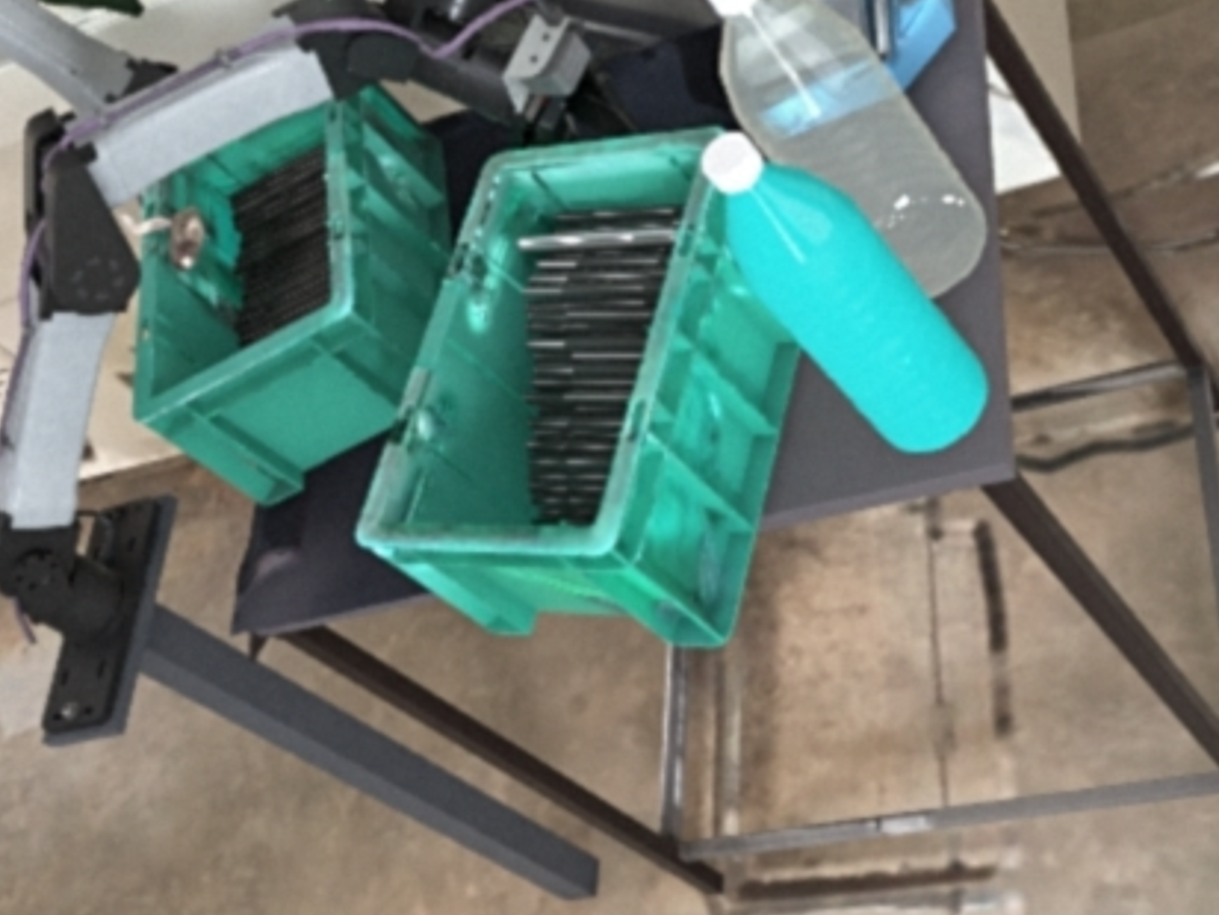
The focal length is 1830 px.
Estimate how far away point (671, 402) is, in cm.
116.4
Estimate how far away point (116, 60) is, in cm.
166.4
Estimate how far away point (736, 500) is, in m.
1.246
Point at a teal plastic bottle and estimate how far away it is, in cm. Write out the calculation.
Pixel: (842, 299)
Opposite edges: (803, 346), (903, 265)
Size in the image = √((903 - 803)² + (346 - 265)²) = 129 px
Physical size ≈ 7.7 cm
Distance = focal length · physical size / size in the image = 1830 · 7.7 / 129 = 109.2 cm
